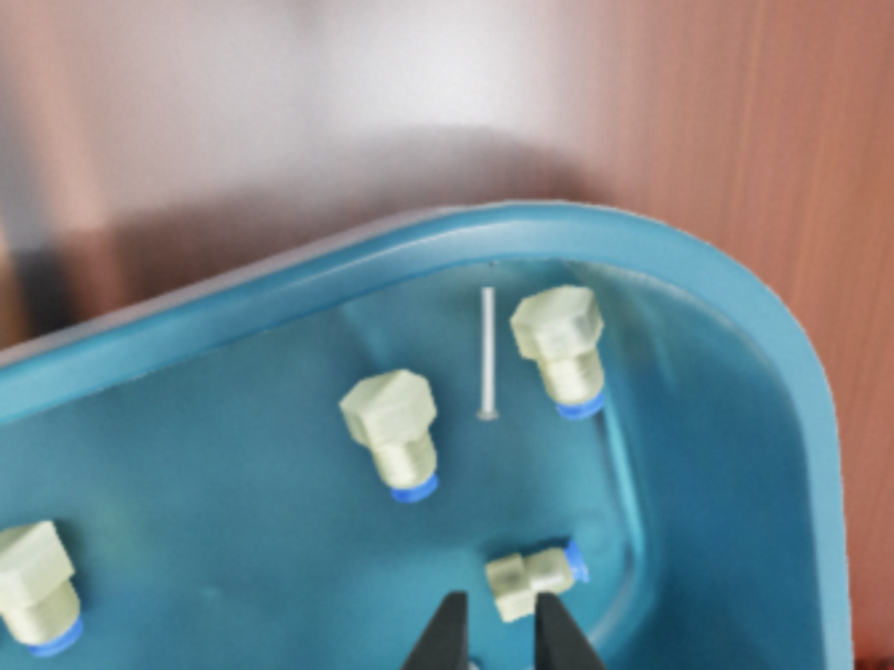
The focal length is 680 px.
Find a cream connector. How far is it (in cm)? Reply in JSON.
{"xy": [379, 421], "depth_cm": 13.6}
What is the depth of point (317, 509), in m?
0.160
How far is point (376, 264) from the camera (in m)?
0.074
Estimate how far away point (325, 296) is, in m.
0.074
